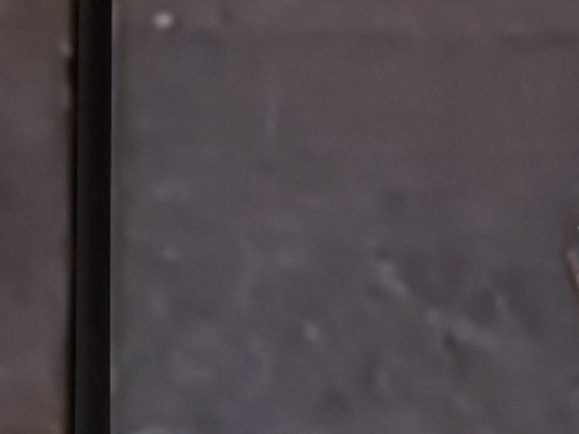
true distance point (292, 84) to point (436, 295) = 40 mm
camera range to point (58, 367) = 225 mm
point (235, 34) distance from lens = 225 mm
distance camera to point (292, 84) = 224 mm
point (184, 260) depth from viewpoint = 225 mm
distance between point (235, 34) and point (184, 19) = 8 mm
